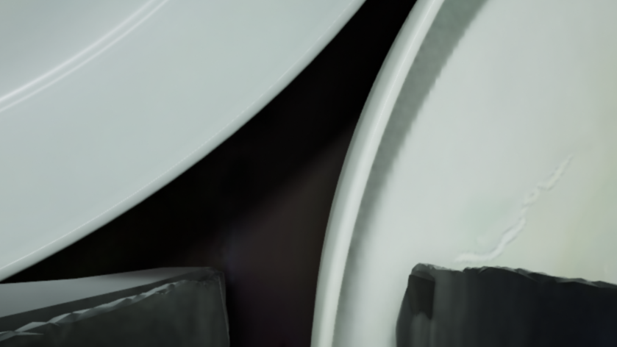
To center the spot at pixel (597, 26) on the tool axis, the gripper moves 44 millimeters right and 36 millimeters up.
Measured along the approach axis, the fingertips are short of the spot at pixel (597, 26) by 23 millimeters.
